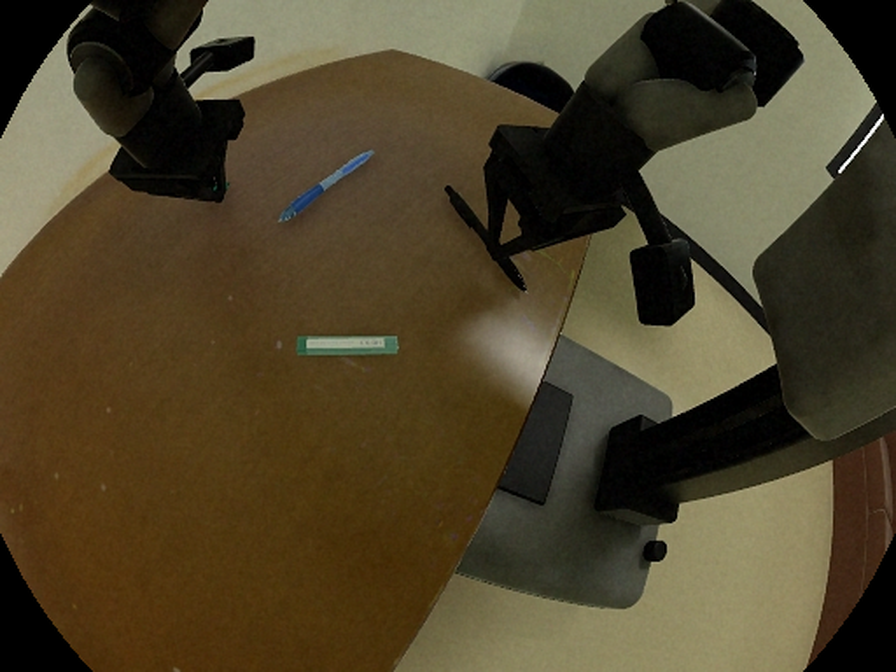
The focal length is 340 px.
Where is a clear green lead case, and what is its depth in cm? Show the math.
Location: (387, 343)
Endpoints: (297, 345), (397, 345)
Size in pixels = 397 − 297 = 100 px
True size ≈ 6.5 cm
Distance from the camera = focal length × true size / size in pixels = 340 × 6.5 / 100 = 22.1 cm
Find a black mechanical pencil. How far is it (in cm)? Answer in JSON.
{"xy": [466, 212], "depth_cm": 29.5}
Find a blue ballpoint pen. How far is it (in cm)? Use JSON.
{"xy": [305, 203], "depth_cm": 25.7}
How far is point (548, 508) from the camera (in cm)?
44.9
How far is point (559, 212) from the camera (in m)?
0.155
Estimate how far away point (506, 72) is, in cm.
99.7
